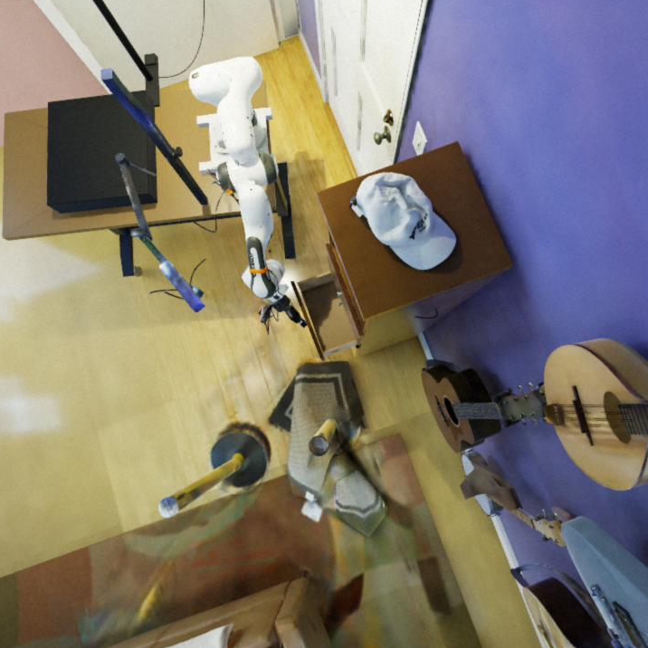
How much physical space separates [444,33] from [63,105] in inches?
65.08

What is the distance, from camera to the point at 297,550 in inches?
94.28

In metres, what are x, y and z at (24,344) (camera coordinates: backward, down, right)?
(-2.674, 0.129, -1.893)

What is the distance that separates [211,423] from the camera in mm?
2535

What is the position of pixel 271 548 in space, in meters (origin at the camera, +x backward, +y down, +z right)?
(-2.404, 1.280, -0.301)

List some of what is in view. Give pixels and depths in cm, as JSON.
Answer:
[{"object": "electric guitar", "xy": [639, 623], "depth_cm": 78.7}, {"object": "light wooden mandolin", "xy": [615, 447], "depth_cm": 71.4}, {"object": "white hat", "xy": [424, 244], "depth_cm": 105.9}, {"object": "acoustic guitar", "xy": [454, 396], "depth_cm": 153.6}, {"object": "barrier post", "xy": [243, 453], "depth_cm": 245.4}]

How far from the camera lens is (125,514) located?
2.48 meters

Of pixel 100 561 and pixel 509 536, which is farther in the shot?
pixel 100 561

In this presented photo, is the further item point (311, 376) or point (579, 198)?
point (311, 376)

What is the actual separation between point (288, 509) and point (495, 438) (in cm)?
125.7

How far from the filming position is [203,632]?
1.99m

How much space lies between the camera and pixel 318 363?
252.3 cm

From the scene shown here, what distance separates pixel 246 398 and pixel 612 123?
2227mm

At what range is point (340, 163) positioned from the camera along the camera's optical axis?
2736 mm

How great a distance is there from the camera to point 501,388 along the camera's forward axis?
154.2 cm

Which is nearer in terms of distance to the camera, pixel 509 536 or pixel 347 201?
pixel 347 201

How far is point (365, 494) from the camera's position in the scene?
2405mm

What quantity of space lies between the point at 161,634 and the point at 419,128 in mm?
2575
